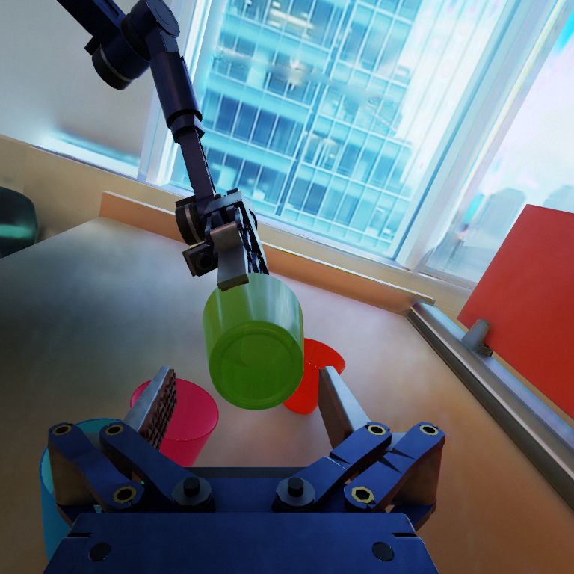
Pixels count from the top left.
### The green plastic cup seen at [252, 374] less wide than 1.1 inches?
No.

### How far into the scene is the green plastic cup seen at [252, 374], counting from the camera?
Approximately 8.0 inches.

